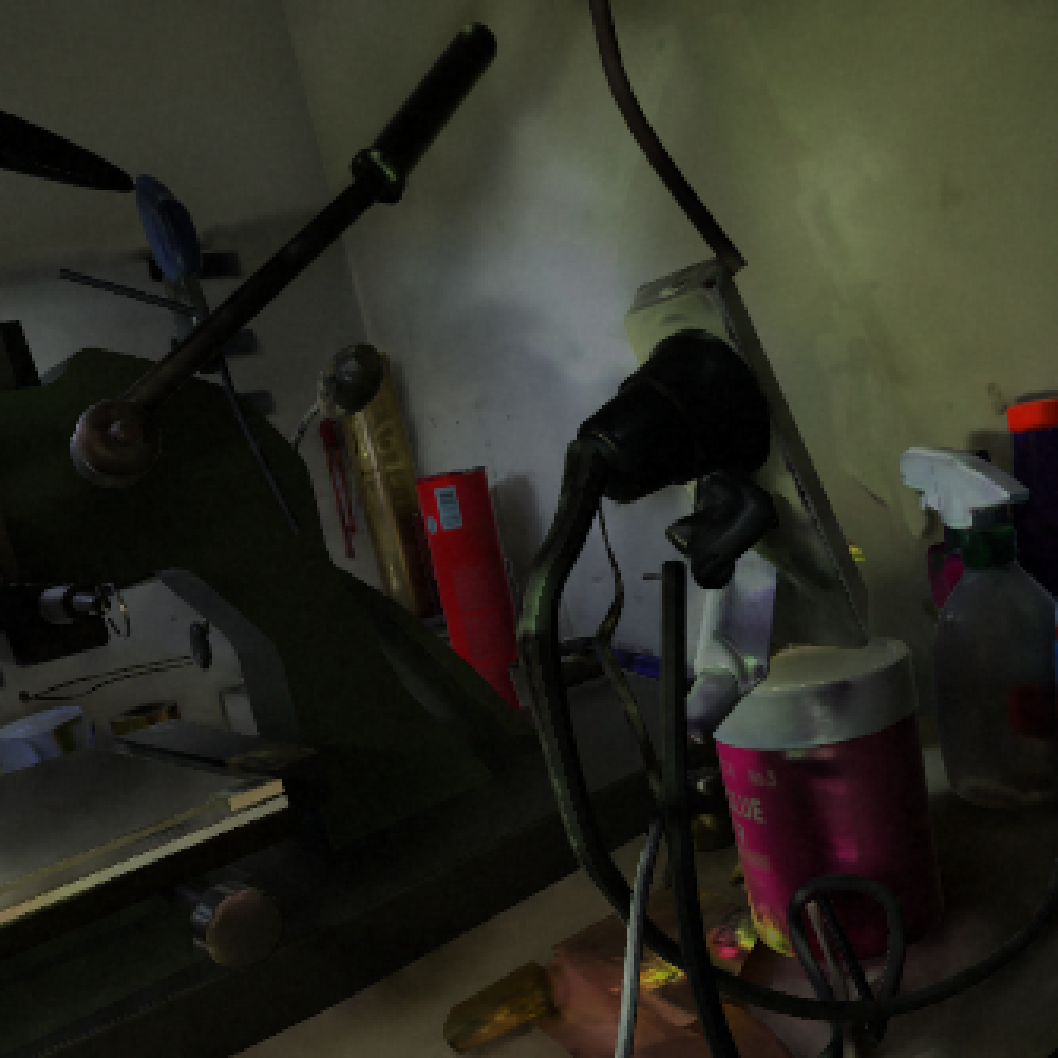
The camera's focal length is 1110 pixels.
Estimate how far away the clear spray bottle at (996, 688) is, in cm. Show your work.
Actual size ~ 13.5 cm
Endpoints: (990, 567), (1002, 807)
Size in pixels = sqrt((1002 - 990)**2 + (807 - 567)**2) = 240 px
Distance = focal length * actual size / size in pixels = 1110 * 13.5 / 240 = 62.4 cm
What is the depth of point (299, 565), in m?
0.685
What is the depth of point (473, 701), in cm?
79.0
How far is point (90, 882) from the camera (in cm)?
49.1
